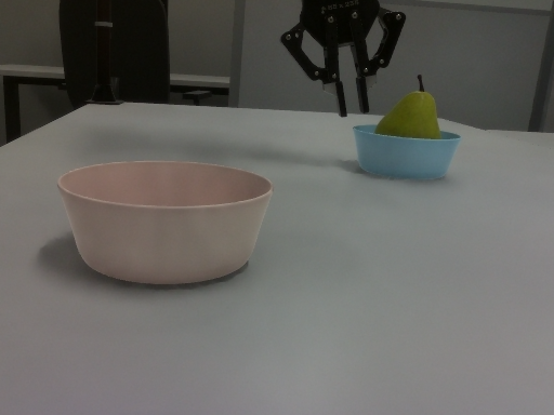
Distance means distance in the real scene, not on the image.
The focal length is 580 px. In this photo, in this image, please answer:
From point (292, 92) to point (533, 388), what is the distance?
5.414ft

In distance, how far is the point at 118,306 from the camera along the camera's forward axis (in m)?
0.273

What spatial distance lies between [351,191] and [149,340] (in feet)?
1.093

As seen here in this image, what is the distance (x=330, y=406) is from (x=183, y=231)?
0.116 metres

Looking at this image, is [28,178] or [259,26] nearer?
[28,178]

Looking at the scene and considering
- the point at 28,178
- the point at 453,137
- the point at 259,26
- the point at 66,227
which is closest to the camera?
the point at 66,227

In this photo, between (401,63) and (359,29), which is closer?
(359,29)

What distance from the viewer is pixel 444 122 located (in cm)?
128.5

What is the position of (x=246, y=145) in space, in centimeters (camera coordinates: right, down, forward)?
(-4.2, -8.4, 78.2)

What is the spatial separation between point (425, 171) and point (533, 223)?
15.6 centimetres

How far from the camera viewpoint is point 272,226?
41.7cm

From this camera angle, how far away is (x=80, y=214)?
0.948 feet

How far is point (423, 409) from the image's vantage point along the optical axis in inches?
8.15

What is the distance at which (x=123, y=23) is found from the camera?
235.9cm

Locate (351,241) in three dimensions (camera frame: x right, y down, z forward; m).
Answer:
(0.050, 0.023, 0.394)

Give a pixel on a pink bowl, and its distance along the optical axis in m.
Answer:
(197, 243), 0.288 m

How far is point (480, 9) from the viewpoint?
1.807 m

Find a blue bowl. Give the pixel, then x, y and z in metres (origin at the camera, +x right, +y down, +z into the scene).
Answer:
(420, 157), at (0.149, -0.052, 0.603)

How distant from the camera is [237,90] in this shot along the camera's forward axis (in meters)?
1.795
